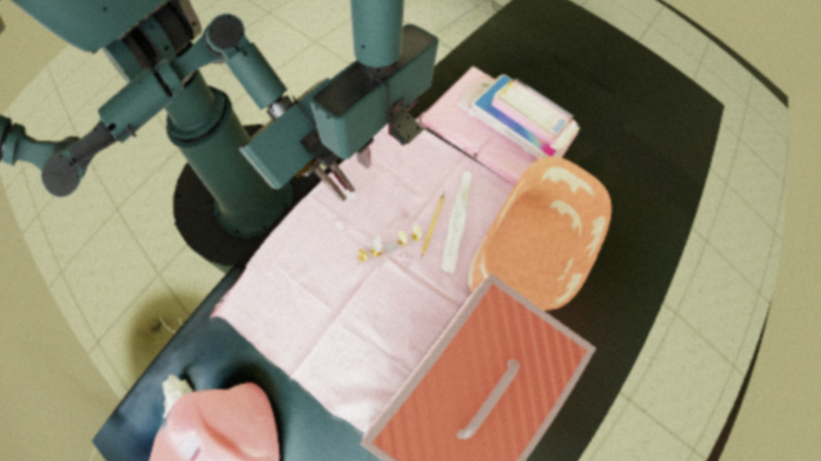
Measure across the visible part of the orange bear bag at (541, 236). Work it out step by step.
True size ≈ 14.1 cm
Edges: (497, 215), (594, 263)
Apparent size = √((594 − 497)² + (263 − 215)²) = 108 px
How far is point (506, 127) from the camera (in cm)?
63.5
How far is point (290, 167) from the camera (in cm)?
51.2
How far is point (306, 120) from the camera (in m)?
0.515
